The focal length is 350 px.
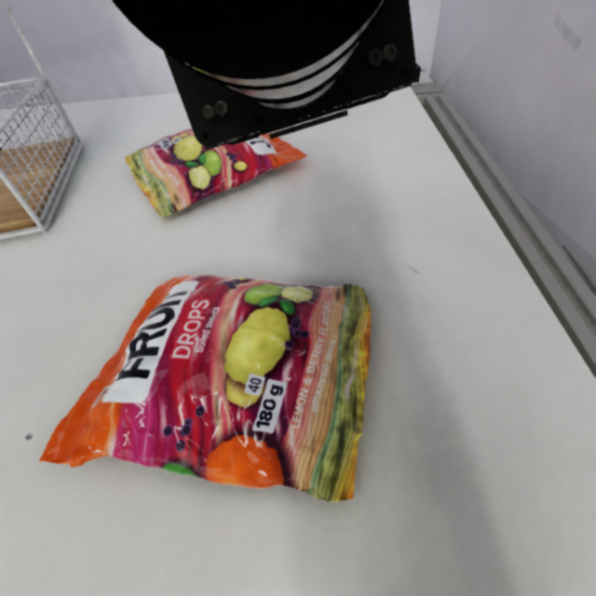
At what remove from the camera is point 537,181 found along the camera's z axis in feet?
1.118

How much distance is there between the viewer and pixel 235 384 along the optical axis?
6.83 inches

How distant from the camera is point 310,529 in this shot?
0.525 ft

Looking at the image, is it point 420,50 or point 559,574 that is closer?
point 559,574

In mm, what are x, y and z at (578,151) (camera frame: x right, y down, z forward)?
(233, -122, 288)

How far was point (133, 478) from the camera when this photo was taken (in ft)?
0.594

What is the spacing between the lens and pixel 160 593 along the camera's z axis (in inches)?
5.87

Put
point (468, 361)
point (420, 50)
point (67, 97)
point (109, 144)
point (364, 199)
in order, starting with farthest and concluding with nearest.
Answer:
point (67, 97)
point (420, 50)
point (109, 144)
point (364, 199)
point (468, 361)

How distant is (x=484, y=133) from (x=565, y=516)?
1.378 feet

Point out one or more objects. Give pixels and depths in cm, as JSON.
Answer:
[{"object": "white wire shelf", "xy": [5, 236], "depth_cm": 32.8}]

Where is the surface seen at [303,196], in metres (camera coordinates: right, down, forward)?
(0.005, -0.100, 0.339)

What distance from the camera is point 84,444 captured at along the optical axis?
0.164 metres

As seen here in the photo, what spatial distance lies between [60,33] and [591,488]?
0.791 meters

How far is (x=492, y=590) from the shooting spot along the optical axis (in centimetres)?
14.1

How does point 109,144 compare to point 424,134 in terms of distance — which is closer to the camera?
point 424,134

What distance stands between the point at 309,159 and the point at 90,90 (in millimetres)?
461

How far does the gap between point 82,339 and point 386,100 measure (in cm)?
46.8

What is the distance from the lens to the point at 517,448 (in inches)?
6.90
